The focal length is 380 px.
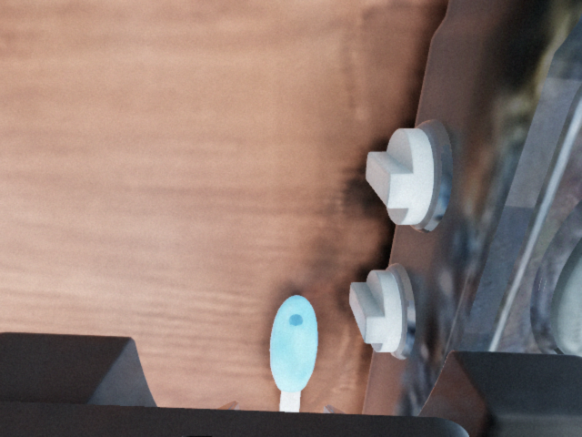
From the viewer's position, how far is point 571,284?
9.0 centimetres

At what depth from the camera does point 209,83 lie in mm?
112

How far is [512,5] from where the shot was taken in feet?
0.25

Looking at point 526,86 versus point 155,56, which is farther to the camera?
point 155,56

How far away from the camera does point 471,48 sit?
0.09 meters

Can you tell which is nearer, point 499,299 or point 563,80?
point 563,80

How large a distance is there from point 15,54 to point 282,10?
0.08 metres

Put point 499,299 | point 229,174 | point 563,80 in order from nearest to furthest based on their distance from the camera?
1. point 563,80
2. point 499,299
3. point 229,174

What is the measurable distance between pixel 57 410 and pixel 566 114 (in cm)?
9.6

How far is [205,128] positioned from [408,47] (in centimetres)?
6.5

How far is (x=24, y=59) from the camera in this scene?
10.7cm

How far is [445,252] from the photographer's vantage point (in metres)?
0.10

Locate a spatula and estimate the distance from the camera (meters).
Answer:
(296, 359), 0.148 meters

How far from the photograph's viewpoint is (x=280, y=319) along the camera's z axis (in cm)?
14.0

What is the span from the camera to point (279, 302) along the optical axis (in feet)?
0.49

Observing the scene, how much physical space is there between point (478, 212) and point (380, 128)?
0.04 m

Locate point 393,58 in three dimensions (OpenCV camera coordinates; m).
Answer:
(0.030, -0.047, 0.110)

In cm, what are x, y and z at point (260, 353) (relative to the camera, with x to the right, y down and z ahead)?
(-1.3, 5.7, 16.0)
